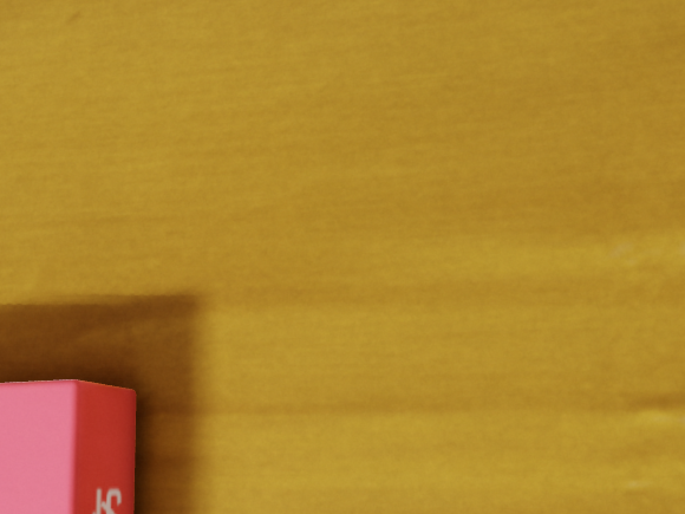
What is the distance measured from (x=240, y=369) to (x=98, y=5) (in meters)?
0.09

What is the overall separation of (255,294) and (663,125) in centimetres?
8.6

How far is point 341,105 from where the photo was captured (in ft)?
0.69

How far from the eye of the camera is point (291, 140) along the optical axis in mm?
213

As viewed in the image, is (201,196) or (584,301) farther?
(201,196)

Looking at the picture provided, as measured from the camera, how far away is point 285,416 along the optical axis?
0.20 meters

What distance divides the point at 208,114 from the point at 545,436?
98 mm

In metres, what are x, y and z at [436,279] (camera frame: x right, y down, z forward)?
(0.018, 0.004, 0.198)

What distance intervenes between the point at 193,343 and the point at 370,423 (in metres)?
0.04

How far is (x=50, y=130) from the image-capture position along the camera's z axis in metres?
0.23

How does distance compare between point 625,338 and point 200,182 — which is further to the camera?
point 200,182

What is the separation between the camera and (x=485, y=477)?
18.8cm

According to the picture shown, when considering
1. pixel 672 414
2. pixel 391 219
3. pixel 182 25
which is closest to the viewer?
pixel 672 414

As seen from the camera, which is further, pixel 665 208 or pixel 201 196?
pixel 201 196

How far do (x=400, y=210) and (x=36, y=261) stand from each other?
8.2cm

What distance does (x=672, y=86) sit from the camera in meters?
0.19

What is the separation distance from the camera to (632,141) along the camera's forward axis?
0.636 feet

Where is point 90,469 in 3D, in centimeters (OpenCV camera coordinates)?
(-4.7, 4.0, 18.9)

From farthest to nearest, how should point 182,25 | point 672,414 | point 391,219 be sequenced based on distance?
1. point 182,25
2. point 391,219
3. point 672,414

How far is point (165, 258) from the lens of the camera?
0.21 meters

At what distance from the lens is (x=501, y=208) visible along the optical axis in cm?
19.8

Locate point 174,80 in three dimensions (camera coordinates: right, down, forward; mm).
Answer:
(-37, -38, 223)

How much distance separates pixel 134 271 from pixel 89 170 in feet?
0.09
